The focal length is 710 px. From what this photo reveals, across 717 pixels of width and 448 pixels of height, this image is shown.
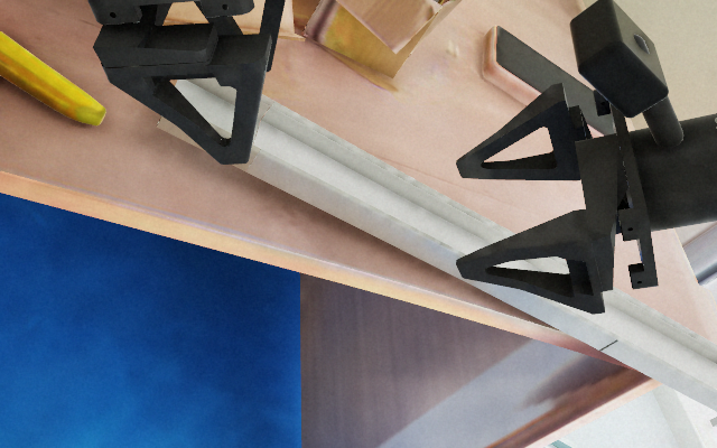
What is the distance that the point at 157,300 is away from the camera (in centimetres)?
117.7

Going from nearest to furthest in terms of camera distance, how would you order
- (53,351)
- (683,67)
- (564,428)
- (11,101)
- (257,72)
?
(257,72), (11,101), (564,428), (683,67), (53,351)

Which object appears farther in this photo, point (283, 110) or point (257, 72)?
point (283, 110)

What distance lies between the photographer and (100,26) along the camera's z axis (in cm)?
45.9

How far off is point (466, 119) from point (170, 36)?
375 mm

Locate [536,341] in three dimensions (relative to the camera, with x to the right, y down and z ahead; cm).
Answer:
(17.9, 11.8, 71.4)

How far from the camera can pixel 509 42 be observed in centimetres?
70.4

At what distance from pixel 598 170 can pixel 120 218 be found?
261 mm

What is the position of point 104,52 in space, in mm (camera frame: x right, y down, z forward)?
(-100, -68, 279)

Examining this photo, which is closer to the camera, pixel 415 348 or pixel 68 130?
pixel 68 130

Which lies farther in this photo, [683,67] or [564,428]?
[683,67]

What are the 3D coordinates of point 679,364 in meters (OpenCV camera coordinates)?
(0.260, 0.114, 0.575)

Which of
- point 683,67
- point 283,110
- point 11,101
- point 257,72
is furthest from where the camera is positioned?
point 683,67

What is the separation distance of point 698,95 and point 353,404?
0.611 m

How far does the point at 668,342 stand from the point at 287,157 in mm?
355

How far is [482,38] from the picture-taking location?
2.376 feet

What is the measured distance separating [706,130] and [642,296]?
278mm

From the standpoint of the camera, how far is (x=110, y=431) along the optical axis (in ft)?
3.349

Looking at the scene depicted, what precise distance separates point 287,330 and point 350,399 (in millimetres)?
265

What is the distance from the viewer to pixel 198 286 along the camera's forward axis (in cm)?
123.2

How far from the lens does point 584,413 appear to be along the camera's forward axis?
0.633 meters

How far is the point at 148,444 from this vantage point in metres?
1.037

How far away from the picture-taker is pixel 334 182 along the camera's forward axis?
1.526 ft
